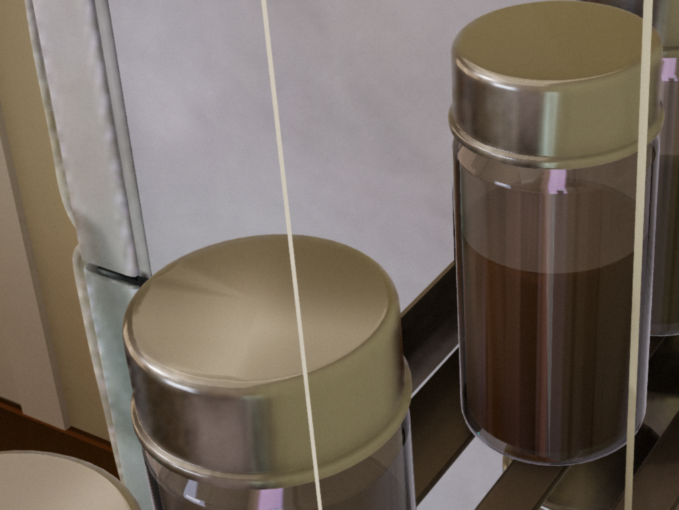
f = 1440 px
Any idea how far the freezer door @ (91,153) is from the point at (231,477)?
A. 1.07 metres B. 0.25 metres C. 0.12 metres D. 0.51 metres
A.
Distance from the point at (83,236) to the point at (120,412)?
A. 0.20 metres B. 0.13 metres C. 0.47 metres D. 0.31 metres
A.
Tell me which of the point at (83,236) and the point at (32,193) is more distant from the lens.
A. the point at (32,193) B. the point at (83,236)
A.
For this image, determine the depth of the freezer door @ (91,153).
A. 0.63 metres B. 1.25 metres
B.
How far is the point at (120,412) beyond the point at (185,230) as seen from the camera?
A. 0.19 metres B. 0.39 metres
A.
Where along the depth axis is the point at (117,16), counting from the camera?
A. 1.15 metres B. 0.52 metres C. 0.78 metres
A.
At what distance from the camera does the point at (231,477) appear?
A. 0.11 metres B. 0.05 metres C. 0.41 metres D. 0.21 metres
D.
